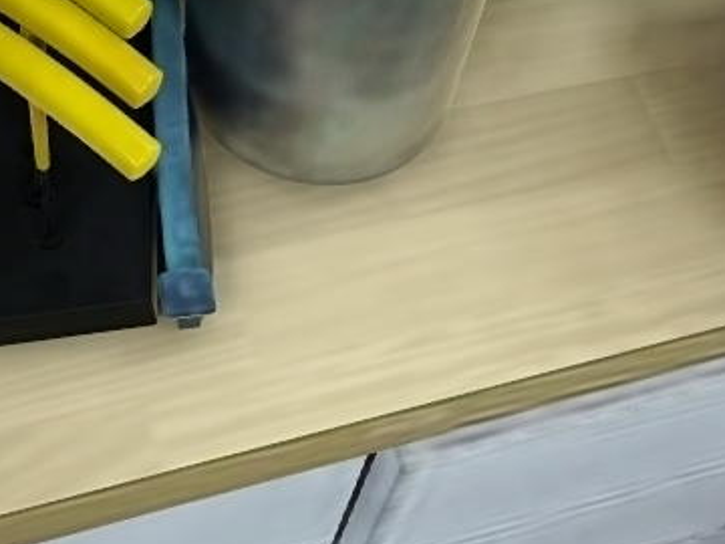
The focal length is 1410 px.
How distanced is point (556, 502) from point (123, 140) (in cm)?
33.3

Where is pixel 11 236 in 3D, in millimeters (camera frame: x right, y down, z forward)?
(-112, -11, 458)

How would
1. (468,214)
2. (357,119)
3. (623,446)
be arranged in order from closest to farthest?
(357,119), (468,214), (623,446)

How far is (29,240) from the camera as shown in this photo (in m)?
0.458

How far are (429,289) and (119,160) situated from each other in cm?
15.4

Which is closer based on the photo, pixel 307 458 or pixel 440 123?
pixel 307 458

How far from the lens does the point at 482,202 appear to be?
1.688ft

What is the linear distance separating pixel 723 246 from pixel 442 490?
145mm

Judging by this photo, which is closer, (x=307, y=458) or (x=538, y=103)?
(x=307, y=458)

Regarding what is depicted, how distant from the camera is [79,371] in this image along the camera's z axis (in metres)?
0.461

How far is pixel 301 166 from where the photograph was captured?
496mm

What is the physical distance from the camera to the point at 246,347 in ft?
1.554

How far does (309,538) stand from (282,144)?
205 mm

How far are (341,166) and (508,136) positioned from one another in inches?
2.86

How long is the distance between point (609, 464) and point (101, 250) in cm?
25.5

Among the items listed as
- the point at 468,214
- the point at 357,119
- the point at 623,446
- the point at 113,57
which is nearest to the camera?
the point at 113,57

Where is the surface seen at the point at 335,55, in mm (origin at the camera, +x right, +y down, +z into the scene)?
(-8, -68, 439)

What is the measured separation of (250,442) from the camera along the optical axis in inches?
18.04

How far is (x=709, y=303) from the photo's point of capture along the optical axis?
0.508 metres

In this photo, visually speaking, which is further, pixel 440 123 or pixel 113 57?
pixel 440 123

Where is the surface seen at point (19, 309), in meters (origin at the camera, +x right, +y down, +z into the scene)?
(-0.108, 0.012, 0.451)

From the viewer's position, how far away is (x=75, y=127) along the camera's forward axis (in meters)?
0.374

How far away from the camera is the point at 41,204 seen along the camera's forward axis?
461mm
